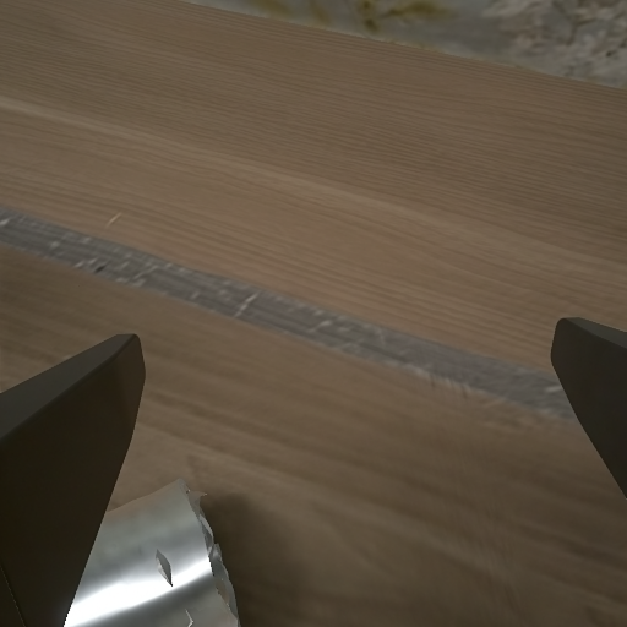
- Tell me the along-axis distance from the gripper's tips to the surface at (544, 81).
(A) 31.4 cm
(B) 17.5 cm
- (A) 31.4 cm
- Tell me the along-axis distance from the gripper's tips to the surface at (298, 374).
(A) 6.1 cm
(B) 22.2 cm
(C) 11.6 cm
(D) 42.3 cm
- (C) 11.6 cm
- Tell me the along-axis distance from the gripper's tips to the surface at (283, 445).
(A) 8.7 cm
(B) 17.8 cm
(C) 4.2 cm
- (A) 8.7 cm
